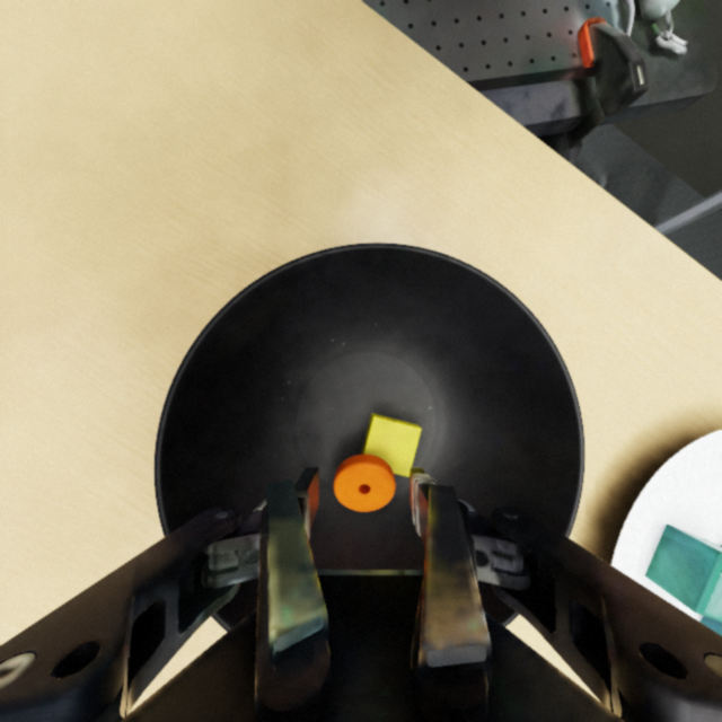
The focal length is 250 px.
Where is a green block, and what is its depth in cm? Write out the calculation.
Location: (694, 573)
Opposite edges: (681, 603), (707, 540)
Apparent span = √((707 − 681)² + (603 − 540)²) = 68 px
Actual span ≈ 4.6 cm
Depth = focal length × actual span / apparent span = 250 × 4.6 / 68 = 16.9 cm
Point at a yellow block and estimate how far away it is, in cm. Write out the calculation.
Location: (386, 445)
Opposite edges: (364, 438), (416, 451)
Apparent span = √((416 − 364)² + (451 − 438)²) = 54 px
Actual span ≈ 3.3 cm
Depth = focal length × actual span / apparent span = 250 × 3.3 / 54 = 15.3 cm
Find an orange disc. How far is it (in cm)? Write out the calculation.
Location: (372, 480)
Opposite edges: (333, 483), (395, 483)
Apparent span = 395 − 333 = 62 px
Actual span ≈ 3.5 cm
Depth = focal length × actual span / apparent span = 250 × 3.5 / 62 = 14.1 cm
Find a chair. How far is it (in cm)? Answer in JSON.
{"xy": [687, 217], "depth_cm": 30.7}
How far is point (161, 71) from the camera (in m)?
0.156
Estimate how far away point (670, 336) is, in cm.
18.5
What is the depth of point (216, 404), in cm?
11.9
